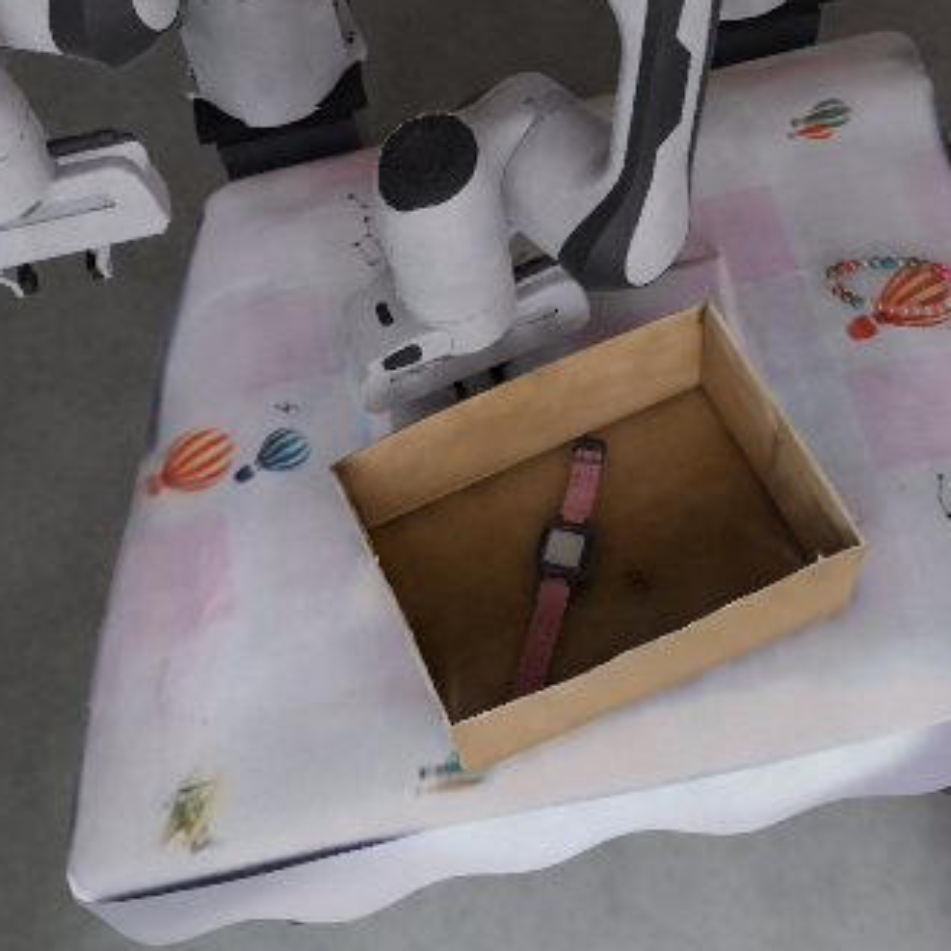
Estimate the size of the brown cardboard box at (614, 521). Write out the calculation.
Actual size: about 34.0 cm
Edge pixels: (399, 618), (800, 438)
Size in the image = sqrt((800 - 399)^2 + (618 - 438)^2) = 440 px
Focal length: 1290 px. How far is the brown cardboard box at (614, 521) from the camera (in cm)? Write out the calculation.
Distance from the camera = focal length * actual size / size in the image = 1290 * 34.0 / 440 = 99.7 cm
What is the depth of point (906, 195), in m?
1.136
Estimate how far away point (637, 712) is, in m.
0.984
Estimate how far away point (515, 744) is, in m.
0.962
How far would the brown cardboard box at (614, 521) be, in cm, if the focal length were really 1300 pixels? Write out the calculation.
Distance from the camera = focal length * actual size / size in the image = 1300 * 34.0 / 440 = 100.5 cm
